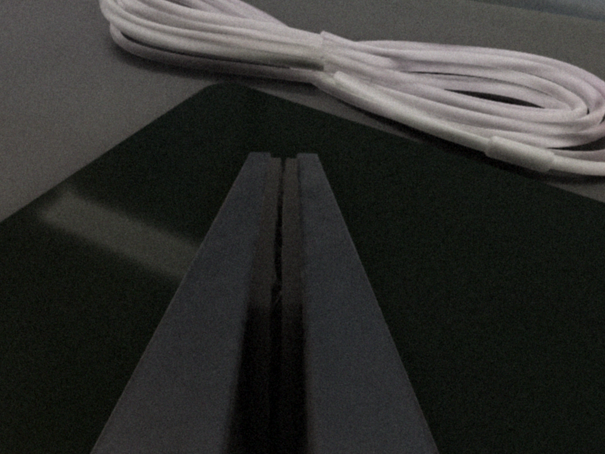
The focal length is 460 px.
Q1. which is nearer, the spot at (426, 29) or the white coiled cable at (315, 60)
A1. The white coiled cable at (315, 60) sits closer.

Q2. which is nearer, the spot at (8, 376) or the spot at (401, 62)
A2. The spot at (8, 376) sits closer.

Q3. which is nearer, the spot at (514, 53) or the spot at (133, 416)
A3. The spot at (133, 416) sits closer.

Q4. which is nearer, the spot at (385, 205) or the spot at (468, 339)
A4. The spot at (468, 339) sits closer.

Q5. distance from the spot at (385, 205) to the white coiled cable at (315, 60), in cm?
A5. Approximately 6.6 cm.

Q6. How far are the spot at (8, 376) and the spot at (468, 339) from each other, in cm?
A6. roughly 8.2 cm

